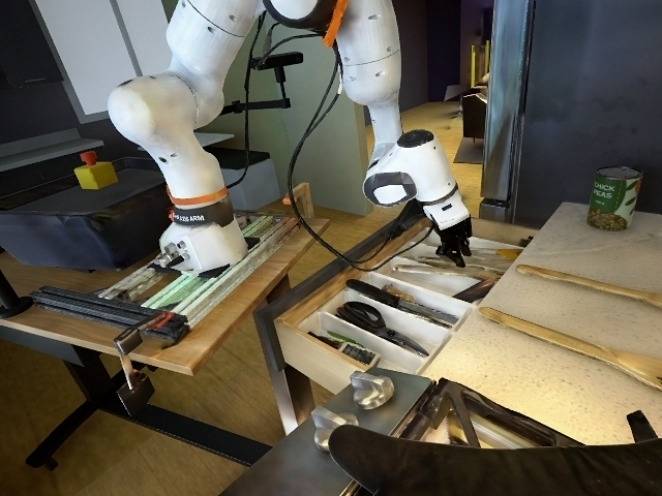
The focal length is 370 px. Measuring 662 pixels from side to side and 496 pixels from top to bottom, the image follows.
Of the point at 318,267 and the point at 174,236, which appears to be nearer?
the point at 174,236

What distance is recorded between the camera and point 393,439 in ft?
1.114

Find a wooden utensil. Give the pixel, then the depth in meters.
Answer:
(576, 280), 0.618 meters

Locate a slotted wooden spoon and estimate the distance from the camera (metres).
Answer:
(635,366), 0.463 metres

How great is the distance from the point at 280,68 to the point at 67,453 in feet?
5.695

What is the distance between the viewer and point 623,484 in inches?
10.99

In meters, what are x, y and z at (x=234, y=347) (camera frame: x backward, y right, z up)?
(-1.970, -0.512, -0.529)

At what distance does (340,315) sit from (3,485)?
164.3 centimetres

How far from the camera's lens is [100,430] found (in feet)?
5.329

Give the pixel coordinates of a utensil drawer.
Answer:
(325, 283)

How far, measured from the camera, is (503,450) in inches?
12.44

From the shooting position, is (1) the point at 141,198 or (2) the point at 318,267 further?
(2) the point at 318,267

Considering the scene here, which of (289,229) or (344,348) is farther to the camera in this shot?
(289,229)

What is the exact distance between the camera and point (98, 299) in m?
0.760

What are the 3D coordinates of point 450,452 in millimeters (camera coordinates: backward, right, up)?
(-318, 102, -175)

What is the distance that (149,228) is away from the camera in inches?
34.99

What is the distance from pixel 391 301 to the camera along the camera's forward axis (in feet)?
2.783

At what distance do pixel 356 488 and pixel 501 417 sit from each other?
0.172m

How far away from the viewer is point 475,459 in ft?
1.015

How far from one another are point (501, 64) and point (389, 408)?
83.5cm
